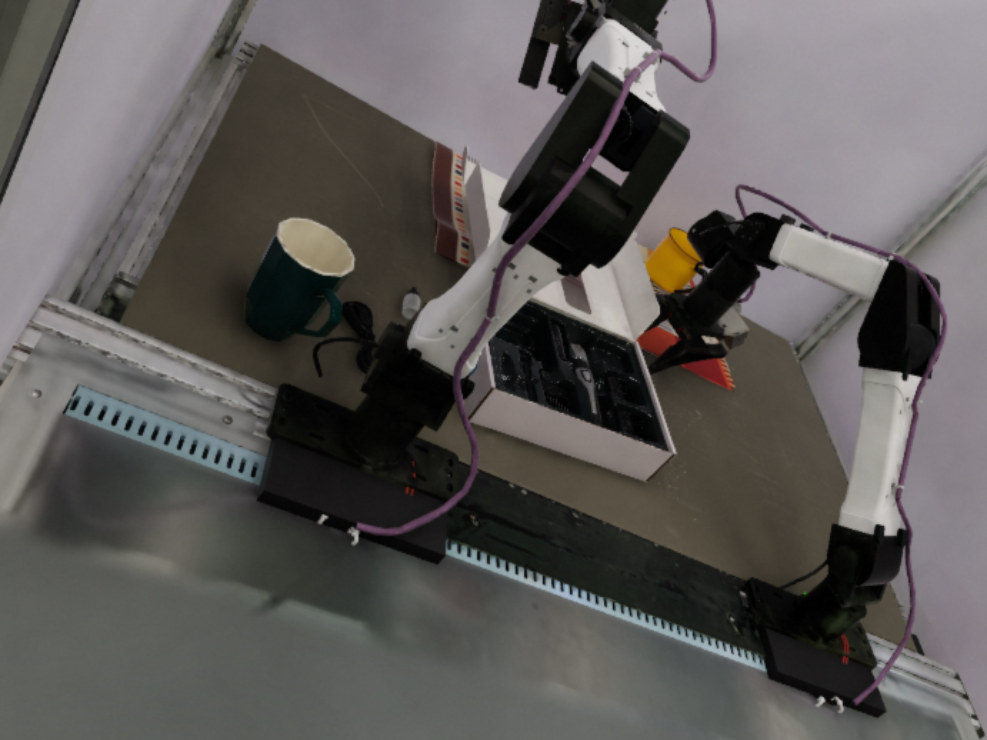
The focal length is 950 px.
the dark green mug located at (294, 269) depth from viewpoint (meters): 0.921
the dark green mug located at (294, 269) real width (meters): 0.086
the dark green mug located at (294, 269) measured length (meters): 0.128
